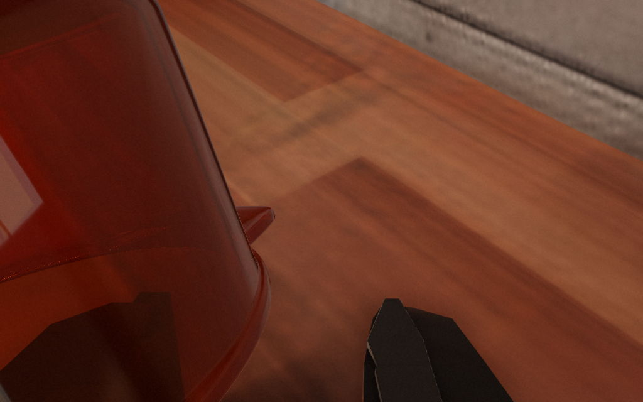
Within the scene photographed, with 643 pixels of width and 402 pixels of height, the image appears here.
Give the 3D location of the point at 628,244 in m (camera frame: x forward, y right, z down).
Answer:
(0.117, 0.059, 0.008)

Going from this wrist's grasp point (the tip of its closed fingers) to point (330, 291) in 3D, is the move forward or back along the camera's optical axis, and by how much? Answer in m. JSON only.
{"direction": "forward", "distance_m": 0.027}

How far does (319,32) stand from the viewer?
0.19m

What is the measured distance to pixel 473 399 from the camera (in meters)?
0.06

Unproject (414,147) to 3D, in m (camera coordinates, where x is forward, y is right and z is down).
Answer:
(0.142, 0.022, -0.013)

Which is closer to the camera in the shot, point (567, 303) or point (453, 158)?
point (567, 303)

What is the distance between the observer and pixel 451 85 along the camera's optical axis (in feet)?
0.54

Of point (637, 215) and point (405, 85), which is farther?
point (405, 85)

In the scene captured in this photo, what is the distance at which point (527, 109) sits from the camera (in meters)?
0.15

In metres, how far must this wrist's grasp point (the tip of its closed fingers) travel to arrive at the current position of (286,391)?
0.01

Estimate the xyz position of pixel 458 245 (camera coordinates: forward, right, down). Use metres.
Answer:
(0.117, 0.026, 0.009)

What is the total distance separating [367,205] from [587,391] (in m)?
0.05

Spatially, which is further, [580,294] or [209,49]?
[209,49]

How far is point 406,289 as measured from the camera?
108 mm

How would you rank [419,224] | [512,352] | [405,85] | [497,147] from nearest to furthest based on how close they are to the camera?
[512,352] → [419,224] → [497,147] → [405,85]

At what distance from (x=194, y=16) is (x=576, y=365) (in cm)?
15.8

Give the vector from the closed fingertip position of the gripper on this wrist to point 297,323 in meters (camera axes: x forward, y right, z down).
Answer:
(0.021, 0.003, -0.001)

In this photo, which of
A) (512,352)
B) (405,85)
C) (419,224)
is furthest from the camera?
(405,85)

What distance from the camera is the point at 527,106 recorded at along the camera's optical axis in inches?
6.13

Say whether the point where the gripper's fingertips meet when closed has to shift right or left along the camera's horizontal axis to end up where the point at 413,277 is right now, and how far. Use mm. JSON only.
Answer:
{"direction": "right", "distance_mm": 23}

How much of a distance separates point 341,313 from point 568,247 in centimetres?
4.6

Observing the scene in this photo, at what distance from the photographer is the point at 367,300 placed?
0.348ft

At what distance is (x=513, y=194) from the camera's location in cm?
12.9

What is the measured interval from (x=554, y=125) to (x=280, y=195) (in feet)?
0.23

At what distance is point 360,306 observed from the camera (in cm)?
10.5
